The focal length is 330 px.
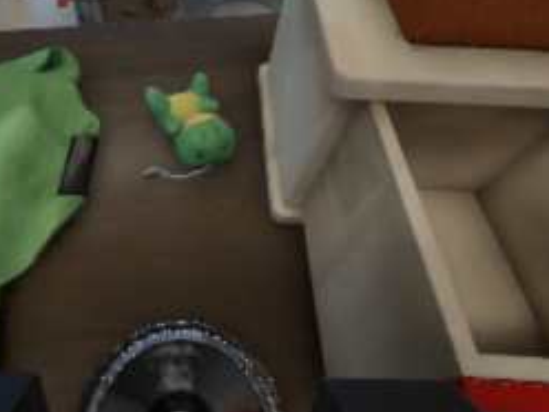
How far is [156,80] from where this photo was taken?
26.1 centimetres

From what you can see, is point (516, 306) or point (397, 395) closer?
point (397, 395)

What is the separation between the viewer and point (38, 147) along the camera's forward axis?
184 millimetres

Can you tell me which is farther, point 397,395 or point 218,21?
point 218,21

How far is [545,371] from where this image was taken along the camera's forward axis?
100 millimetres

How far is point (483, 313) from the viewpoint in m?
0.203

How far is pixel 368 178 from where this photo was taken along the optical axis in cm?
13.9

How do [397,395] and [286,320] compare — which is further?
[286,320]

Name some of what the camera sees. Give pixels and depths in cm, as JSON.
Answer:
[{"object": "green doll", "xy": [189, 111], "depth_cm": 21.6}]

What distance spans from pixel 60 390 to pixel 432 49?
0.707 feet

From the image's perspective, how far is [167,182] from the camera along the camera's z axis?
0.211 meters

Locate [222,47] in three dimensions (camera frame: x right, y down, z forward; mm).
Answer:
(-58, -149, 303)

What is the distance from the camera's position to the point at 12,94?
18.4 centimetres

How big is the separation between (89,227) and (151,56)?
17.7 cm

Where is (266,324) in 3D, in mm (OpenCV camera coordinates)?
(-11, 62, 182)

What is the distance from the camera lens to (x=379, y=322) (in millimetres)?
128

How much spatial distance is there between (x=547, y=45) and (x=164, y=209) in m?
0.184

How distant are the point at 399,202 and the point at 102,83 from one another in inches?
9.64
